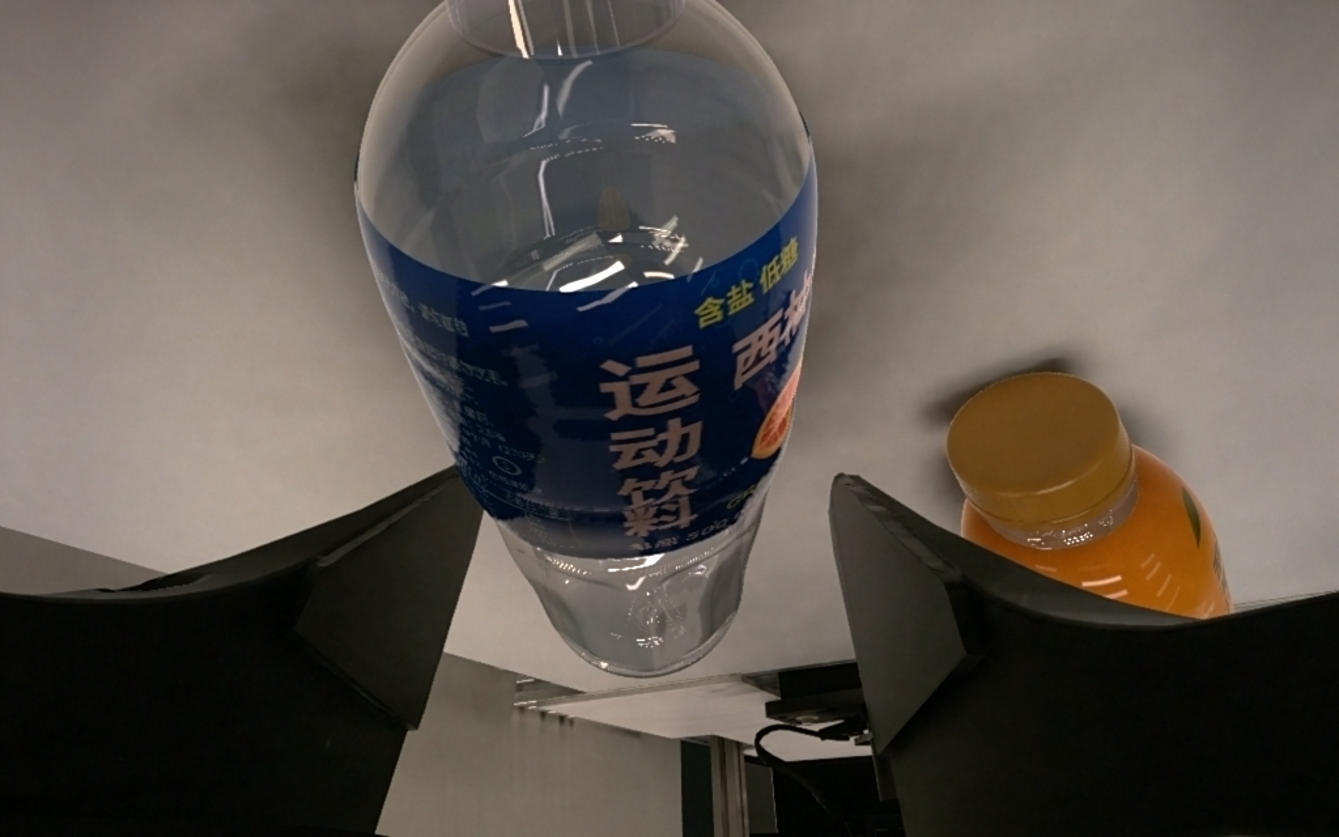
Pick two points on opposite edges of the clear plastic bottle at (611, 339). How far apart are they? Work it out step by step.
Real size ≈ 5.4 cm
Endpoints: (399, 339), (805, 339)
Size in pixels = 805 − 399 = 406 px
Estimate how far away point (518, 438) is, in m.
0.082
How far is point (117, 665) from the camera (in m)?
0.059
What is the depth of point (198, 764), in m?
0.070
